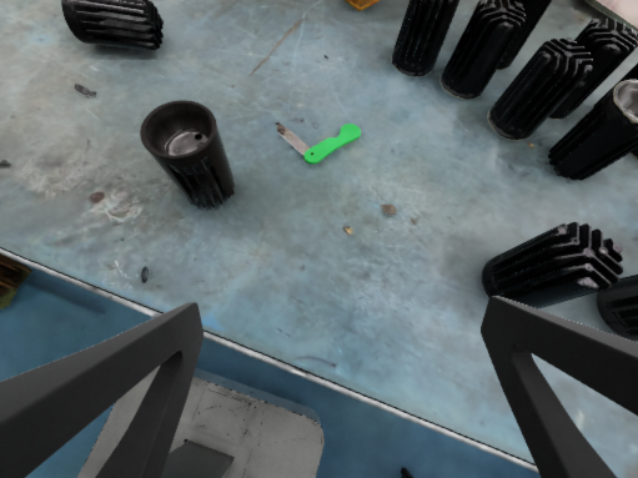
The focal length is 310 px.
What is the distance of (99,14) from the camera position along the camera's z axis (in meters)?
0.298

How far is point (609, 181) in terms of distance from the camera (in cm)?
29.6

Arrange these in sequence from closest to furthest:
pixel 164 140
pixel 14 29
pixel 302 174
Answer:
pixel 164 140
pixel 302 174
pixel 14 29

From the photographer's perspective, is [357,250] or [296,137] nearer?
[357,250]

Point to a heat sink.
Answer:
(621, 112)

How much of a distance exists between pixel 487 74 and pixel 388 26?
0.141m

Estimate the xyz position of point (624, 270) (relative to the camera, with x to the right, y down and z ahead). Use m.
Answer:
(0.263, 0.027, 0.262)

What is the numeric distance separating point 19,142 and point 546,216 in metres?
0.490

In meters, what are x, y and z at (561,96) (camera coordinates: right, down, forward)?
(0.209, -0.123, 0.264)

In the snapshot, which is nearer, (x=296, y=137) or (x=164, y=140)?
(x=164, y=140)

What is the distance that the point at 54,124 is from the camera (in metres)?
0.293

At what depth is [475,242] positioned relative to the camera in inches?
10.44

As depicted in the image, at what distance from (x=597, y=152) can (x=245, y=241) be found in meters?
0.306

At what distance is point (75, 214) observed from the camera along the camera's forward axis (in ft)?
0.849

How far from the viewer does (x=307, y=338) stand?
22.9cm

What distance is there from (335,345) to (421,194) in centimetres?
15.6

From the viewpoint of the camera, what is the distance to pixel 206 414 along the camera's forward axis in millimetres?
720

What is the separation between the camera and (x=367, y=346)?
9.00 inches
